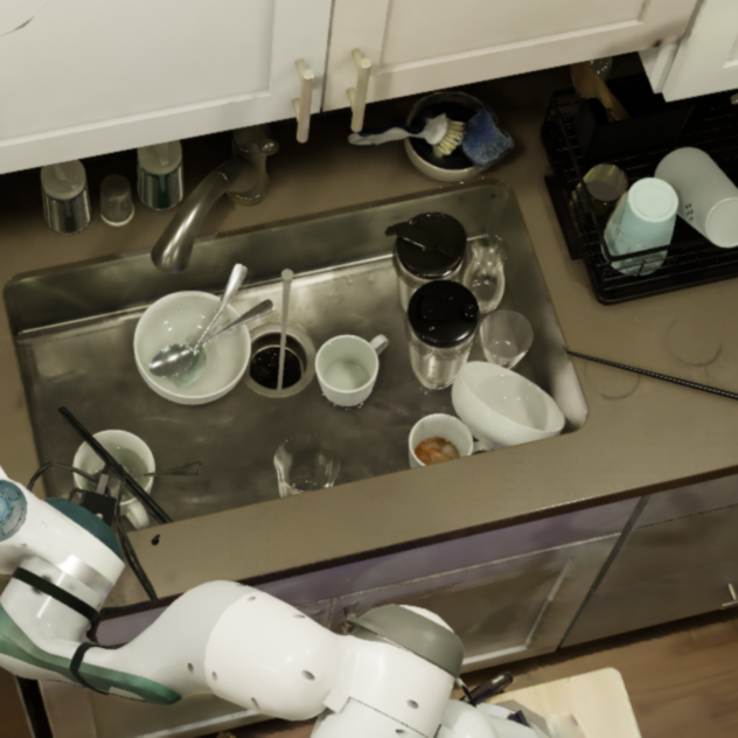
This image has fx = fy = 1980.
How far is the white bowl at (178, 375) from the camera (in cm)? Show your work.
True span ~ 16.3 cm
Edge pixels: (134, 347), (251, 347)
Span in pixels = 251 - 134 = 117 px
Distance from the camera = focal length * true span / span in pixels = 1980 * 16.3 / 117 = 275.8 cm
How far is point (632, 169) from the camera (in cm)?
278.5
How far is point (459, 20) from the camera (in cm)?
205.8
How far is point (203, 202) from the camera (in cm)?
252.5
